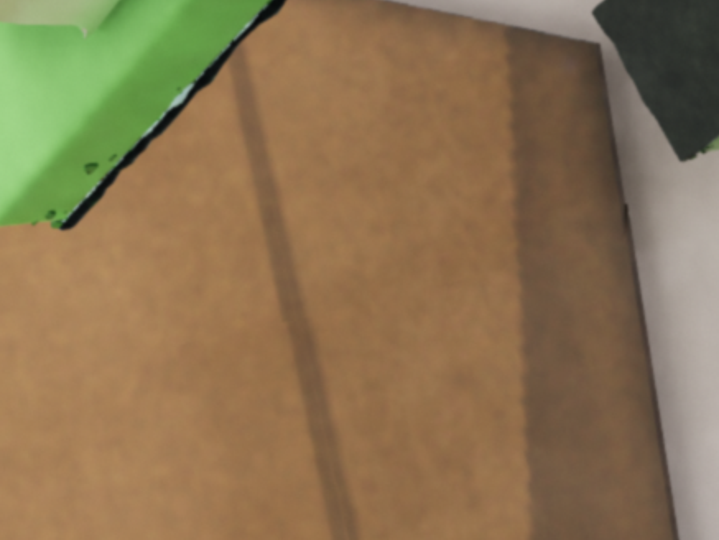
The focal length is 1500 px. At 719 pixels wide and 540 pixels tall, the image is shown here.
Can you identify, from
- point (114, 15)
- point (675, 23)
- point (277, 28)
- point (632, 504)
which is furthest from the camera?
point (277, 28)

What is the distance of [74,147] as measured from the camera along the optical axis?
0.108 metres

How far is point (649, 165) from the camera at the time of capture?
0.728 feet

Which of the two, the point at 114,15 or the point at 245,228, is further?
the point at 245,228

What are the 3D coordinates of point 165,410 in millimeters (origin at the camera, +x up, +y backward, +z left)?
(-20, -210, 27)

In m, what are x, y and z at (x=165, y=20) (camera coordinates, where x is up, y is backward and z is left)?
(0.016, -0.096, 0.012)

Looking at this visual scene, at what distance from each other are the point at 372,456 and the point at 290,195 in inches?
1.57

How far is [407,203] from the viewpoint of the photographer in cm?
21.7

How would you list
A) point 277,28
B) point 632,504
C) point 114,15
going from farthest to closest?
1. point 277,28
2. point 632,504
3. point 114,15

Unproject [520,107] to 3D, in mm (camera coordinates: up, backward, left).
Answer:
(24, -220, -24)

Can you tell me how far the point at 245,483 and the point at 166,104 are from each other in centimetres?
10.8

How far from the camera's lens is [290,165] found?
0.219m

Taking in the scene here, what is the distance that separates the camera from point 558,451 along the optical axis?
0.677ft

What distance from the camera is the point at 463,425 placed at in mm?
208

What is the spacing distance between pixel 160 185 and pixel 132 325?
0.021 meters

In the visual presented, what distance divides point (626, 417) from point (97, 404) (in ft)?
0.242

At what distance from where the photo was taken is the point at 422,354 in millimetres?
211

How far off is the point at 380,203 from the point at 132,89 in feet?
0.380

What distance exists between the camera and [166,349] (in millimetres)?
213

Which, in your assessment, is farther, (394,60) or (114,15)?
(394,60)

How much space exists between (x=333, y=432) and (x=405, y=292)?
2.2 cm

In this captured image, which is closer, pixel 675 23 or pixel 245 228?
pixel 675 23

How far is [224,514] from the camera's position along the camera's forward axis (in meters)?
0.206
